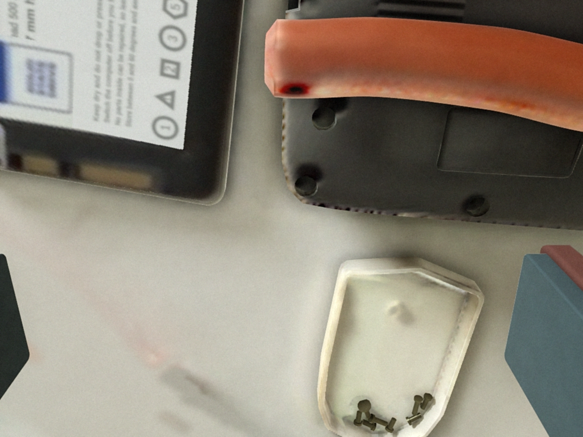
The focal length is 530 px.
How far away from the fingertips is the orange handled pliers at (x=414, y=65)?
4.3 centimetres
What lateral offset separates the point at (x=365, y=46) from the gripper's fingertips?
Right 1.6 centimetres
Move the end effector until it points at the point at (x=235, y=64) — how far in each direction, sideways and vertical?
Left 1.0 centimetres; up 2.8 centimetres
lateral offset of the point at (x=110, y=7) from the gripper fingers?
Left 3.8 centimetres
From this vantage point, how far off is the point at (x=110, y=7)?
12.2 centimetres
